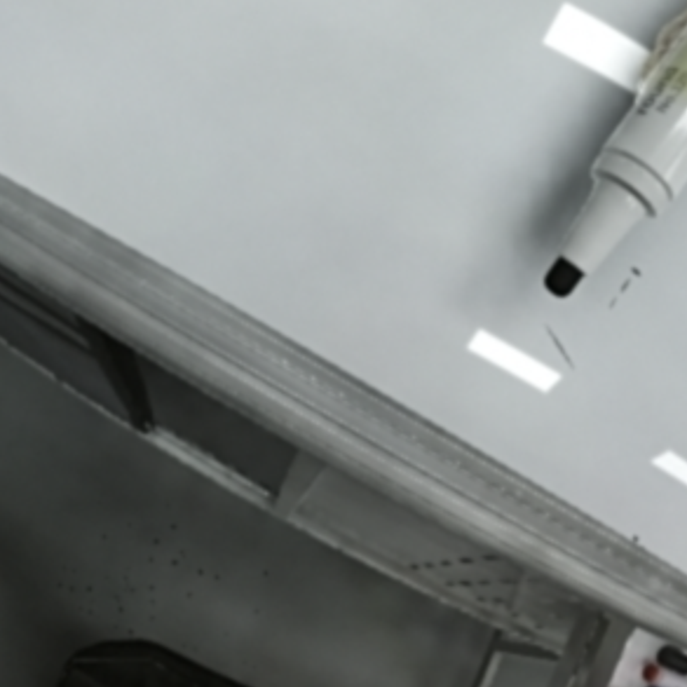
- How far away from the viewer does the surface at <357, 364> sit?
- Roughly 11.7 cm.
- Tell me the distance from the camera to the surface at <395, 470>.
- Roughly 11.5 cm.
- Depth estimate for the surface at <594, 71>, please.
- Roughly 9.5 cm.
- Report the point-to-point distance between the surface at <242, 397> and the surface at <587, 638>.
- Roughly 30.1 cm.
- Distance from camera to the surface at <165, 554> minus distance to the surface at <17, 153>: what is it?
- Roughly 67.7 cm.
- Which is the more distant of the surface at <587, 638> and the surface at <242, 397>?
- The surface at <587, 638>.
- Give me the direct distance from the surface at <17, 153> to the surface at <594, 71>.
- Roughly 14.5 cm.
